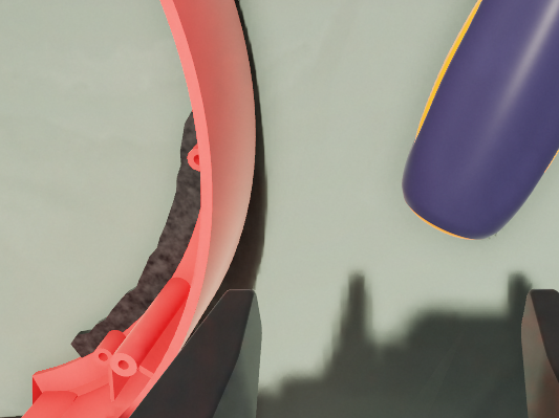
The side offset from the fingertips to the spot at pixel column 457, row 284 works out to 2.0 cm right.
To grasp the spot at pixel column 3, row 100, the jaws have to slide left.
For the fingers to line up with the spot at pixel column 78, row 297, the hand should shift 9.7 cm left.
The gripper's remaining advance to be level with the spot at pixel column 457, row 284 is 7.4 cm.
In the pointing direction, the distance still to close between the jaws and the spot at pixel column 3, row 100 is 10.3 cm.
